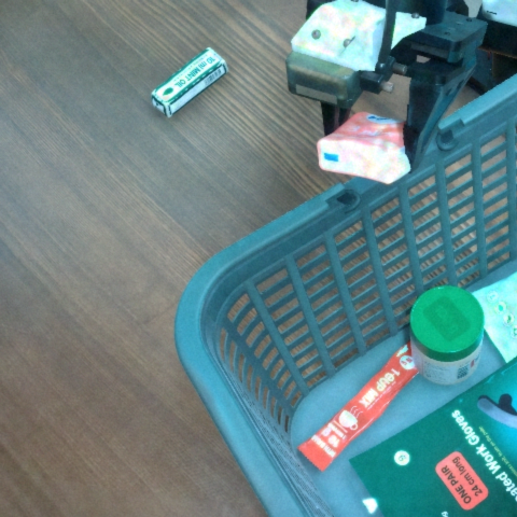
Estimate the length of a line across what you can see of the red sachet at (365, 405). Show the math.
Physical size: about 3.1 cm
Opposite edges: (355, 395), (377, 418)
Size in pixels = sqrt((377 - 355)^2 + (418 - 395)^2) = 32 px
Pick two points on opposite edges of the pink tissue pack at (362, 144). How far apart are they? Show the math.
Physical size: about 5.5 cm
Opposite edges: (324, 136), (405, 154)
Size in pixels = sqrt((405 - 324)^2 + (154 - 136)^2) = 83 px
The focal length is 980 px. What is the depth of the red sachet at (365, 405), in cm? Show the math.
Depth = focal length * physical size / size in pixels = 980 * 3.1 / 32 = 94.9 cm
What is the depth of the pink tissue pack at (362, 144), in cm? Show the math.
Depth = focal length * physical size / size in pixels = 980 * 5.5 / 83 = 64.9 cm
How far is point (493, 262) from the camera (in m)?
1.03
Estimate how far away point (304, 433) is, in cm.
93.2
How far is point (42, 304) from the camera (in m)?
1.06
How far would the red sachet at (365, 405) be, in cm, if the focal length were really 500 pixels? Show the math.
Depth = focal length * physical size / size in pixels = 500 * 3.1 / 32 = 48.4 cm
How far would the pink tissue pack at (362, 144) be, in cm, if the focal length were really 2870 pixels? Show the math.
Depth = focal length * physical size / size in pixels = 2870 * 5.5 / 83 = 190.2 cm
